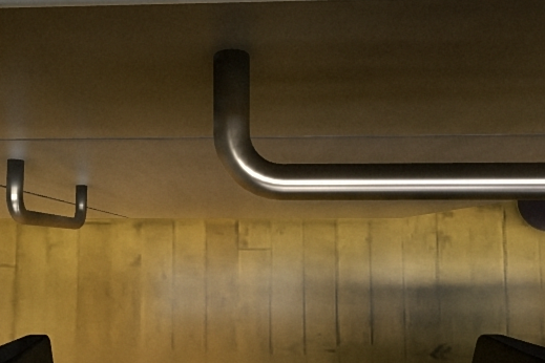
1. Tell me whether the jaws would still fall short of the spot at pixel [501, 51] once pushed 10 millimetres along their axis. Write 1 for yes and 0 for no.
1
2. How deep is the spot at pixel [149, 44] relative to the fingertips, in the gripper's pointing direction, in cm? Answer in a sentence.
Along where the gripper points, the separation between its tips and the spot at pixel [149, 44] is 2.3 centimetres.
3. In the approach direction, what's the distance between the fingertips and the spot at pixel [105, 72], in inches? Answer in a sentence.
Depth-wise, along the approach, the spot at pixel [105, 72] lies in front of the fingers by 1.5 inches.
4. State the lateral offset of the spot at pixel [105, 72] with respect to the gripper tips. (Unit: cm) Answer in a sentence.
Relative to the jaws, the side-to-side position of the spot at pixel [105, 72] is 3.6 centimetres to the left.
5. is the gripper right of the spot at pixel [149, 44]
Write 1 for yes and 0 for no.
1
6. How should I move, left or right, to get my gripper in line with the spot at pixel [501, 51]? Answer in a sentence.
From the hand's current position, the spot at pixel [501, 51] is to the right.
